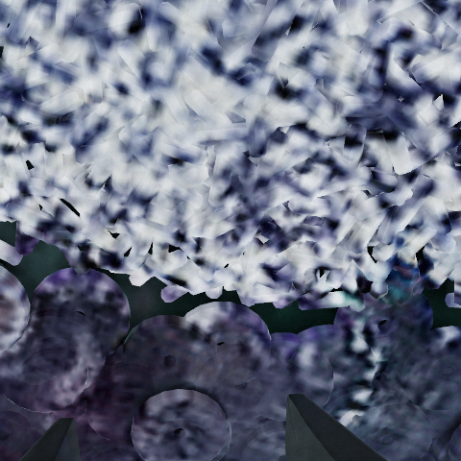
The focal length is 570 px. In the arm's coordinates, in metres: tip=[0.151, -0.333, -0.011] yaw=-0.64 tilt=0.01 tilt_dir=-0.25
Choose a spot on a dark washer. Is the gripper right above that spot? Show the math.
Dark washer: at (173, 403)
Where the gripper would land: (180, 413)
Offset right in the image ~ -0.001 m
Offset up in the image ~ 0.003 m
Image right, in the arm's axes = (cos(yaw), sin(yaw)) = (cos(-0.64), sin(-0.64)) = (0.802, -0.597)
Image up, in the arm's axes = (-sin(yaw), cos(yaw)) = (0.597, 0.802)
Move = offset right * image right + offset up * image up = -0.001 * (0.802, -0.597) + 0.003 * (0.597, 0.802) = (0.001, 0.003) m
Target = tip + move = (0.151, -0.333) + (0.001, 0.003) = (0.152, -0.330) m
Distance to move = sqrt(0.001**2 + 0.003**2) = 0.003 m
Lined up (within 0.02 m)? 0.003 < 0.02, so yes
